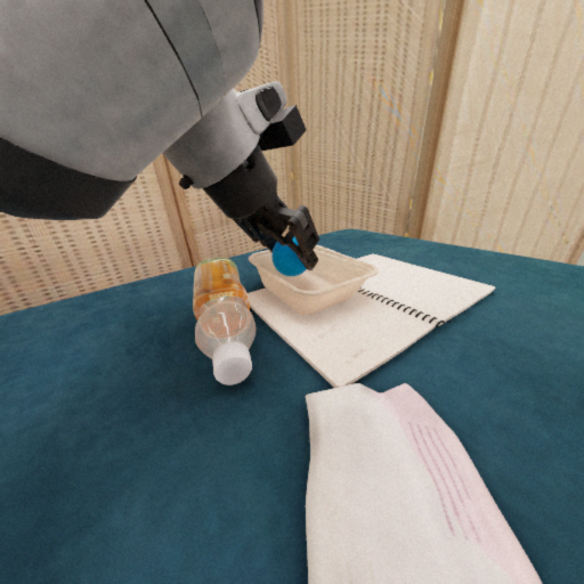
Compared with the point at column 191, row 477, the clear bottle seen at column 216, row 319 is farther from the lens by 2.6 inches.
The point at column 236, row 120 appears at a camera distance of 8.0 inches.
The estimated depth of the point at column 289, row 359 from the camera is 9.5 inches.
Seen from the camera, the white spiral notebook seen at column 391, row 324 lies at a depth of 10.6 inches.
Comparing the point at column 429, row 500 and the point at column 54, row 465, the more distant object is the point at column 54, row 465.
